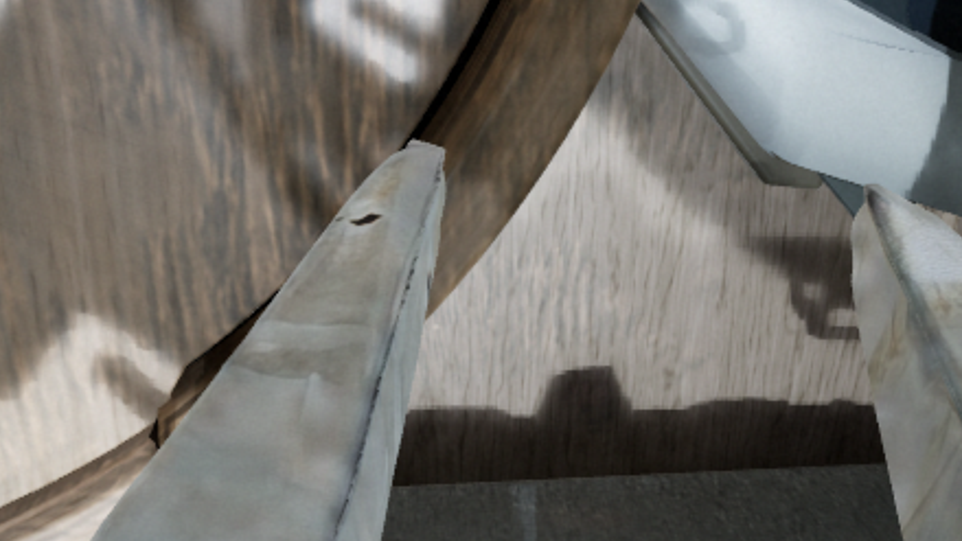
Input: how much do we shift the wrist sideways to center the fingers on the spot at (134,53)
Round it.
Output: Probably 8 cm to the left.
